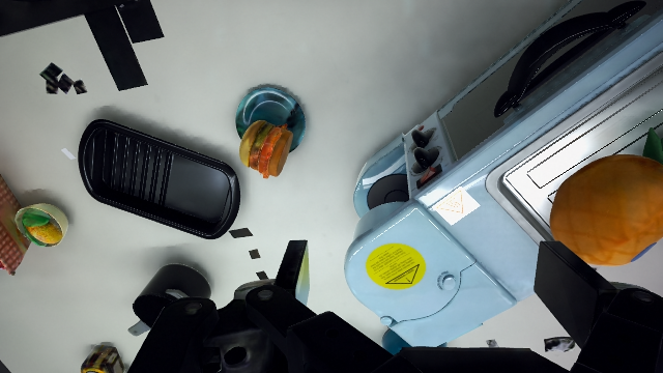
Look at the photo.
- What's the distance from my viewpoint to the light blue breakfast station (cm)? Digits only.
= 42.1
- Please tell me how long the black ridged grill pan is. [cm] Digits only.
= 25.9
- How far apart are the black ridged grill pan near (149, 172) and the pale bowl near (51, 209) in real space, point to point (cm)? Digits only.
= 19.3
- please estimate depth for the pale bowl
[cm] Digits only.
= 70.3
